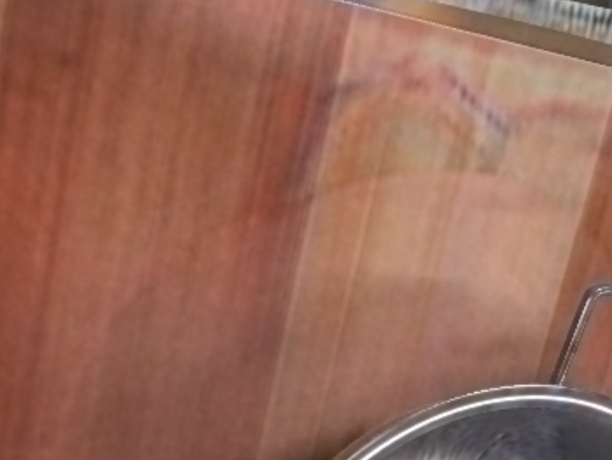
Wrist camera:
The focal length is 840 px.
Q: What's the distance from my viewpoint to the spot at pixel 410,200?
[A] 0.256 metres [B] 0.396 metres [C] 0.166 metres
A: [C]
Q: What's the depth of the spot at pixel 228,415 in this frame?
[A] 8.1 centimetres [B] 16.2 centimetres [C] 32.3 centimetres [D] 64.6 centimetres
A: [B]
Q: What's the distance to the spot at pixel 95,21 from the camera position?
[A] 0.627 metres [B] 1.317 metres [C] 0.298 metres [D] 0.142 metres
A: [D]
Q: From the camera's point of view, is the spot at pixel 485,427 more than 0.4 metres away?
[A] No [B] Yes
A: [A]
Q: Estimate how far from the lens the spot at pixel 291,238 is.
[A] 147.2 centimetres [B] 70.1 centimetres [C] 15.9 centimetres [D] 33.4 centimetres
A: [C]
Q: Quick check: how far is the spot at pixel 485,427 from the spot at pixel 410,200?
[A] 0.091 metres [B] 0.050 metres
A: [B]
